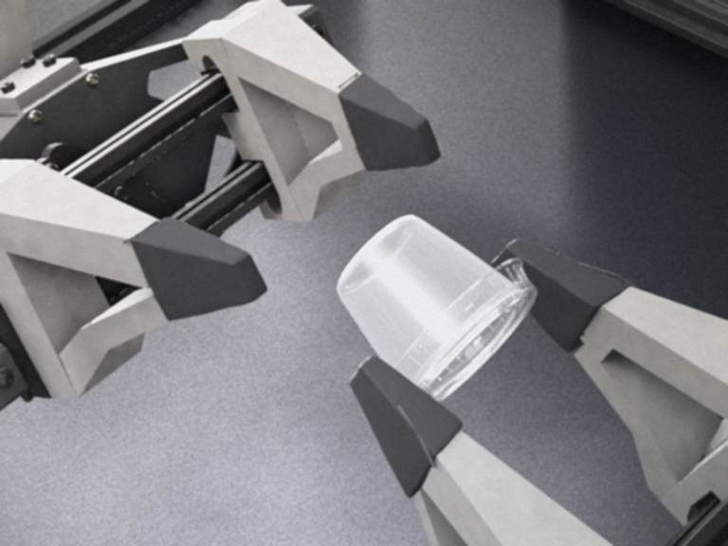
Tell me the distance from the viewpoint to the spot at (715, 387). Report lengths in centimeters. about 46.8 cm
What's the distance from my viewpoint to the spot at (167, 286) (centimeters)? about 48.8 cm
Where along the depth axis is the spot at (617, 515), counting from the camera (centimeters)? about 74.9 cm
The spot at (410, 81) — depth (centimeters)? about 95.2 cm
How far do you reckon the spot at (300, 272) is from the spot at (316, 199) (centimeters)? about 29.3 cm
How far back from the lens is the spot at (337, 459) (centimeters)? about 77.7 cm
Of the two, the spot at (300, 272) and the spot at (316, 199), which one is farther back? the spot at (300, 272)
